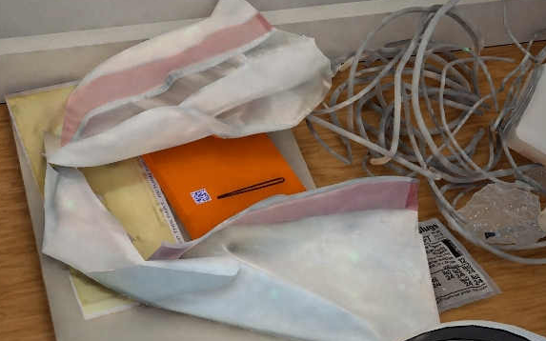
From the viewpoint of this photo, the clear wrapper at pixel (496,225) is 34.1 in away.
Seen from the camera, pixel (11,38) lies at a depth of 35.2 in.
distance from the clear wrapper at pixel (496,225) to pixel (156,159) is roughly 10.3 in
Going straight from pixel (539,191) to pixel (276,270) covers 9.5 in.
